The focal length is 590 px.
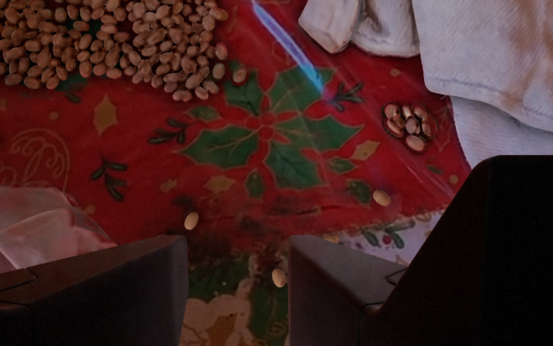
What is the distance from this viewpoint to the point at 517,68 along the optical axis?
0.997ft

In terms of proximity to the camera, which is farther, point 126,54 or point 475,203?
point 126,54

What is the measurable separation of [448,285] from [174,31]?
1.018 ft

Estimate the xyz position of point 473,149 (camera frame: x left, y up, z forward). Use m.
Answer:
(-0.103, 0.012, 0.308)

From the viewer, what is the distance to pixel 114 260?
0.07 m

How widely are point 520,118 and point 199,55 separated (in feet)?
0.57

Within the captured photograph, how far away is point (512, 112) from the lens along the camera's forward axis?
30.3cm

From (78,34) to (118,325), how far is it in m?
0.29

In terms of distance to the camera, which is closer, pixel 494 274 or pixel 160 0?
pixel 494 274

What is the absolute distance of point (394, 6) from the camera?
318 mm

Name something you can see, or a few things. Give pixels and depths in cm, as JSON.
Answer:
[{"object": "bean", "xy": [412, 141], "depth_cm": 30.6}]

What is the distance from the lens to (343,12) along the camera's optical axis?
0.31m

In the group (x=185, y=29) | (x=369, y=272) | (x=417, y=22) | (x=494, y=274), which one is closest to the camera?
(x=494, y=274)

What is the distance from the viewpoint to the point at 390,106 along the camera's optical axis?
311 mm

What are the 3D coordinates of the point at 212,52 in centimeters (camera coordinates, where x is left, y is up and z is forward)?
(3.5, 6.6, 32.0)

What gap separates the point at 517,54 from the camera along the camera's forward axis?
0.30m

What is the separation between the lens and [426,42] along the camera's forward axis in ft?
0.99
